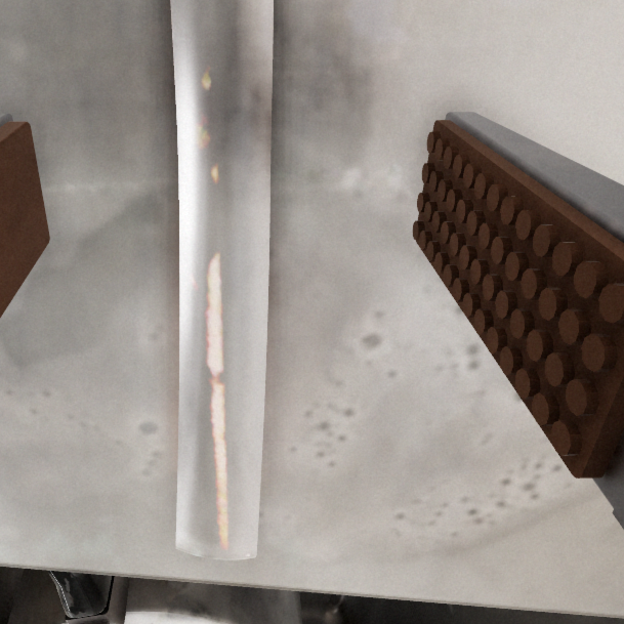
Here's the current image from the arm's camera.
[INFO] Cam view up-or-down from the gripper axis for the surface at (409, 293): Down
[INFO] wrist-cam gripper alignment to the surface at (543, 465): 9 centimetres to the right, 9 centimetres down
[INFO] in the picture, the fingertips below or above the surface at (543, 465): Above
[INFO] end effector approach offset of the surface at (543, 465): 2 centimetres
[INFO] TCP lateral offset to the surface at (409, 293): 4 centimetres to the right
